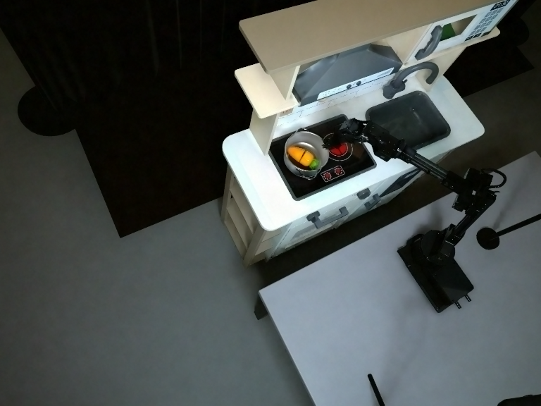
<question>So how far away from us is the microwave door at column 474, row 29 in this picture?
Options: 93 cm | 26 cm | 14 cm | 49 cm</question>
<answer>93 cm</answer>
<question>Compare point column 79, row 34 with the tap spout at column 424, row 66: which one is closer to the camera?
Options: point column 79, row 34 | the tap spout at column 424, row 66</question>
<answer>the tap spout at column 424, row 66</answer>
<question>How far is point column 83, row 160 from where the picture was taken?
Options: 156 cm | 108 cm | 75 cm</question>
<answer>156 cm</answer>
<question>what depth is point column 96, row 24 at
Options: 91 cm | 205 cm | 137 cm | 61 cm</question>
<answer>137 cm</answer>
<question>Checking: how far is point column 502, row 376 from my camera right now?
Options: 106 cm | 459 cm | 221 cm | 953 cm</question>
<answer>106 cm</answer>
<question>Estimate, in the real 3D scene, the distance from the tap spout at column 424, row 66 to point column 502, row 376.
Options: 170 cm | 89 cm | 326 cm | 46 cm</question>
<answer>89 cm</answer>
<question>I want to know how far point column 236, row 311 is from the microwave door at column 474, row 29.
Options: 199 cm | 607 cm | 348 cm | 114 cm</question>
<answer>114 cm</answer>
